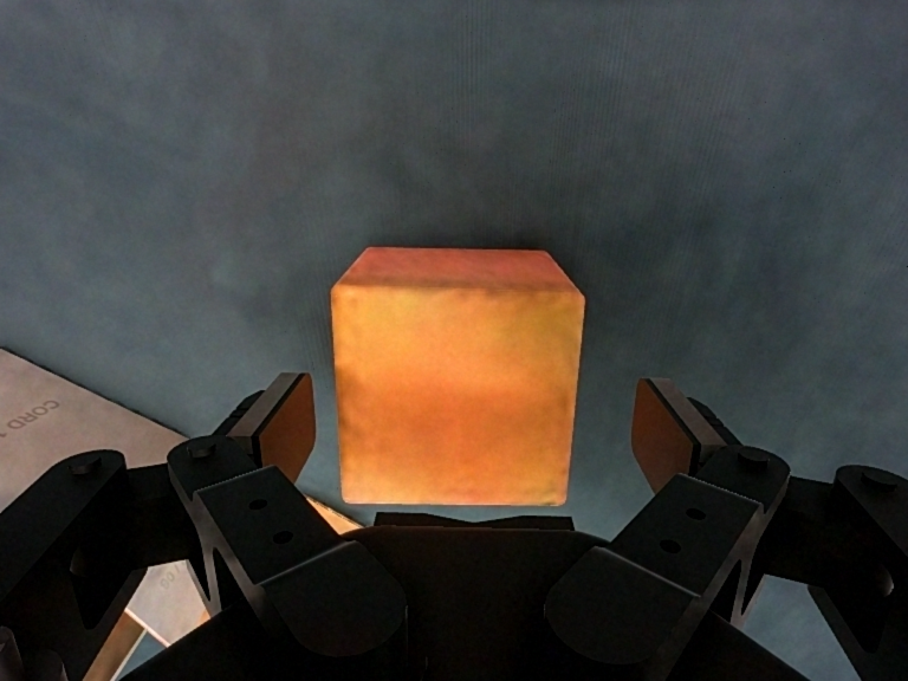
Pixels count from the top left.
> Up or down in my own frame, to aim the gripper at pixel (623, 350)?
down
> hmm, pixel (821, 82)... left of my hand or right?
right
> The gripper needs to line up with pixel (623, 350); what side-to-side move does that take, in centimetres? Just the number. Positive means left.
-6.1
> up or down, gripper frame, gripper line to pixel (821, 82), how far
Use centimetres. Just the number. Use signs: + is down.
-8.7
